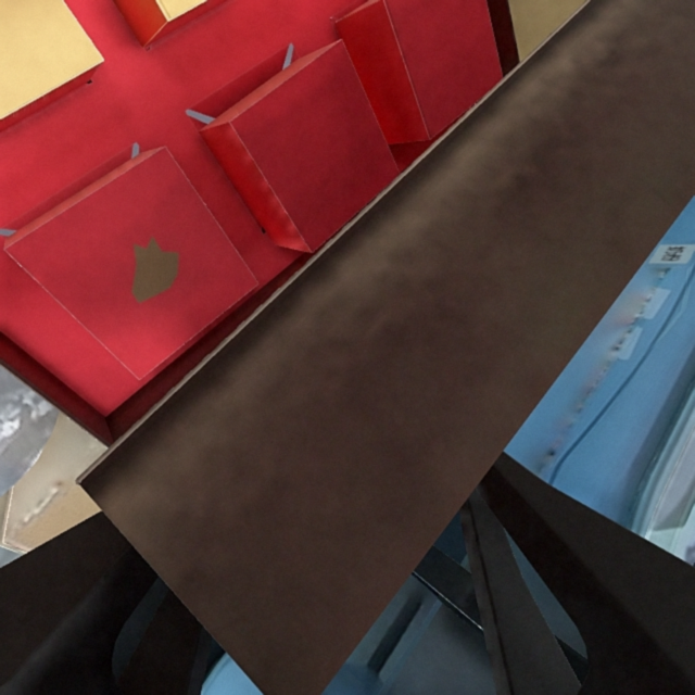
(1) Camera distance of the brown lid @ (263, 458)?
1) 0.097 m 2) 0.045 m
Solution: 2
(2) Camera distance of the surface at (512, 485)?
1) 0.027 m 2) 0.080 m 3) 0.136 m 4) 0.046 m
Solution: 2
(3) Camera distance of the small red box @ (336, 151)?
1) 0.147 m 2) 0.252 m 3) 0.086 m
Solution: 2
